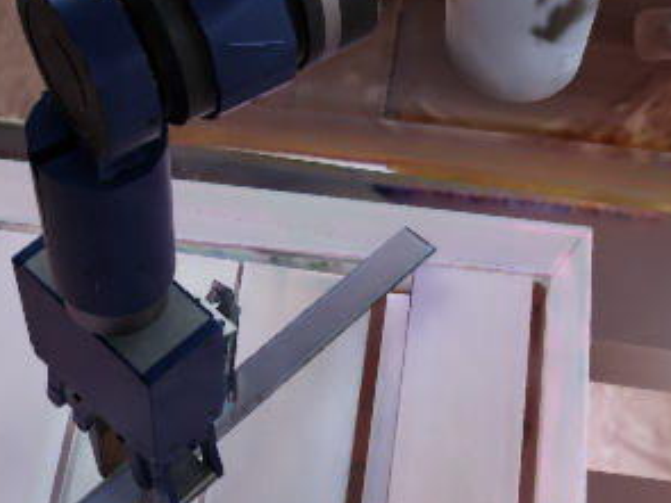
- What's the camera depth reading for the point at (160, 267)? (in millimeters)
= 588
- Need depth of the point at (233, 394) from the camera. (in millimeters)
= 817
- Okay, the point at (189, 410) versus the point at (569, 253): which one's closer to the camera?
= point at (189, 410)
